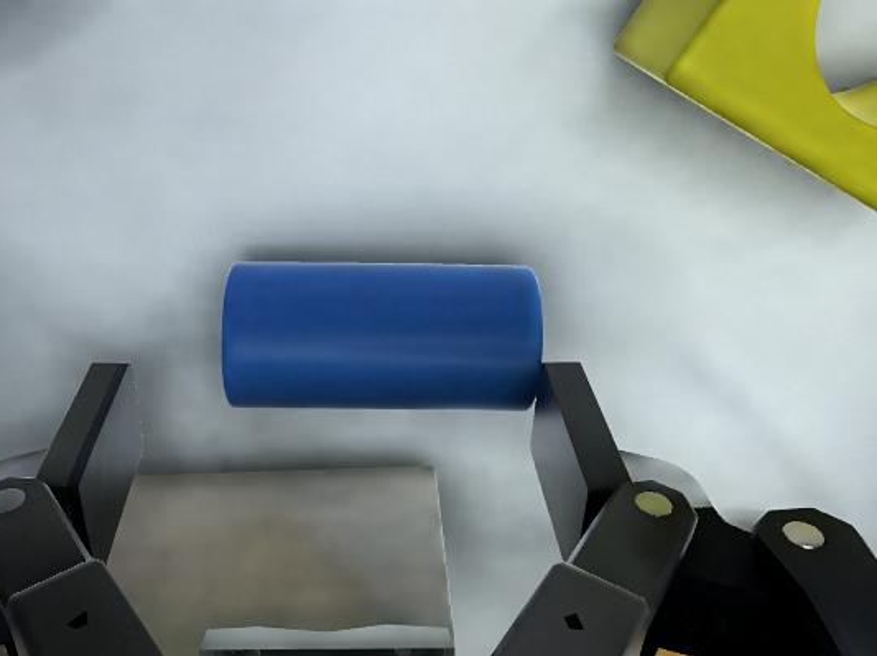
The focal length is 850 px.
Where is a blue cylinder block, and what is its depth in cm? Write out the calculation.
Position in the image: (269, 331)
Endpoints: (222, 334), (542, 338)
Size in pixels = √((542 − 222)² + (338 − 334)²) = 320 px
True size ≈ 6.1 cm
Depth = focal length × true size ÷ size in pixels = 850 × 6.1 ÷ 320 = 16.2 cm
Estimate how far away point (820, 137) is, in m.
0.14
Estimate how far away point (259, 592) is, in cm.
17.8
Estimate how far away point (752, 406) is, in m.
0.20
